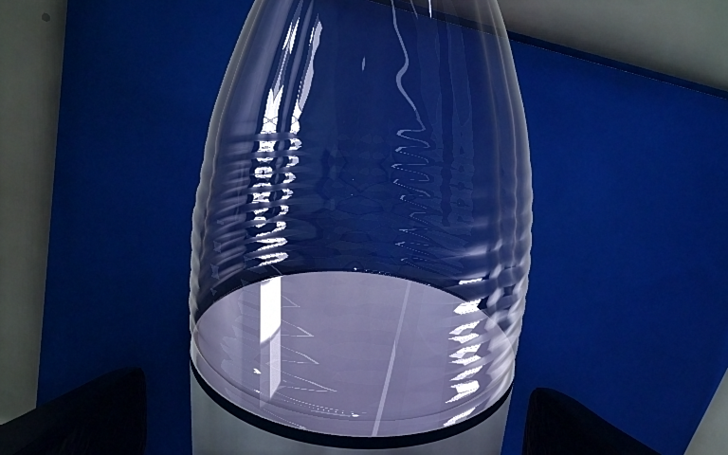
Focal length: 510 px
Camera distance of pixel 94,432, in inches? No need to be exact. Pixel 94,432 sits about 4 inches away.
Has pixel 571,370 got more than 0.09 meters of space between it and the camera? Yes
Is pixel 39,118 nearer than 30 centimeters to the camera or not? Yes
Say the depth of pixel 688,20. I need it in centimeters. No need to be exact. That's 13 centimeters.
